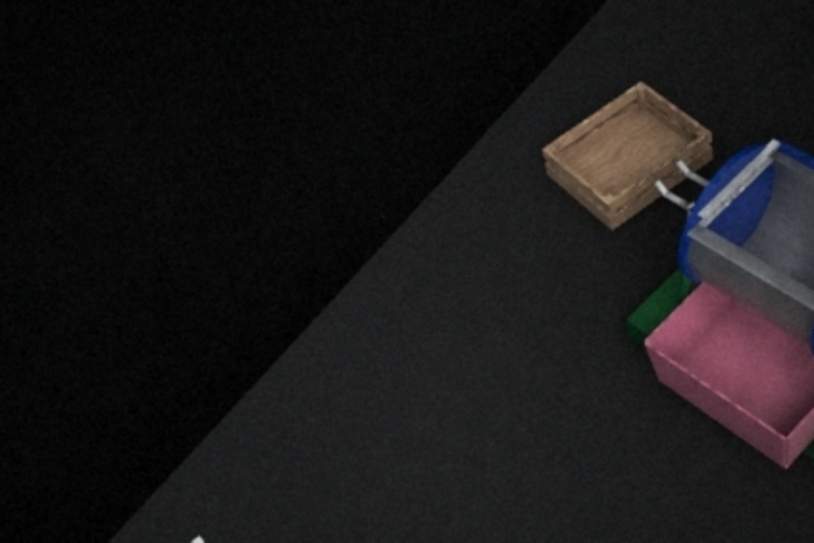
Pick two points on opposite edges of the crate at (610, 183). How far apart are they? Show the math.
Real span ~ 11.9 cm
Opposite edges: (571, 194), (684, 113)
Apparent span = sqrt((684 - 571)**2 + (194 - 113)**2) = 139 px
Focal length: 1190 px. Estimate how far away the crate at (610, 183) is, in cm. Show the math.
Depth = focal length * real span / apparent span = 1190 * 11.9 / 139 = 101.9 cm
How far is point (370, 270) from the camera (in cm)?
104.1
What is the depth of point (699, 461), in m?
0.855
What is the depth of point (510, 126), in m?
1.110
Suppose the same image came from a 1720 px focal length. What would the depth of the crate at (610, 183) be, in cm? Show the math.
Depth = focal length * real span / apparent span = 1720 * 11.9 / 139 = 147.3 cm
